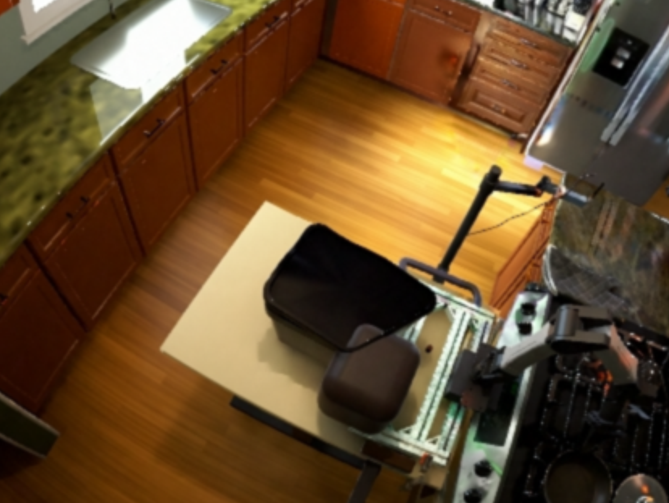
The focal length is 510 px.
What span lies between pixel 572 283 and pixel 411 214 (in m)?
1.349

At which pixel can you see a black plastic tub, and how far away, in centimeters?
(323, 267), 130.6 centimeters

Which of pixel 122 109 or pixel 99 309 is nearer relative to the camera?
pixel 122 109

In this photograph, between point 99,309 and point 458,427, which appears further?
point 99,309

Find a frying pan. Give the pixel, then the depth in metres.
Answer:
(569, 481), 1.113 metres

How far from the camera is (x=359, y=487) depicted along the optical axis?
1.229 metres

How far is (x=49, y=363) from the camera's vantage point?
5.976 ft

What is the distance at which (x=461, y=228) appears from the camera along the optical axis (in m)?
1.443

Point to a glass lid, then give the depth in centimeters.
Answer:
[639, 500], 105.8 centimeters

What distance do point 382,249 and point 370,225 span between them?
0.159 metres

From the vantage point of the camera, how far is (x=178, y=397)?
2.089 meters

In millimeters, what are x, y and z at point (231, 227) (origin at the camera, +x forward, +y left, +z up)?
(2589, 532, 119)

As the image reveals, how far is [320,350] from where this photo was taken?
1.301 m

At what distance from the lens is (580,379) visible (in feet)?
4.297

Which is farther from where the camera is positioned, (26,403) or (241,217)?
(241,217)

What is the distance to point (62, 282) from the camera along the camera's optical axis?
5.653ft

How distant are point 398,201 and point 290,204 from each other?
60.6cm

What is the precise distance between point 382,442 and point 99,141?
4.346ft

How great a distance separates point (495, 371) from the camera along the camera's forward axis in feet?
3.885

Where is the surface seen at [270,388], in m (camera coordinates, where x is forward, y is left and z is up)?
(1.347, 0.178, -0.375)
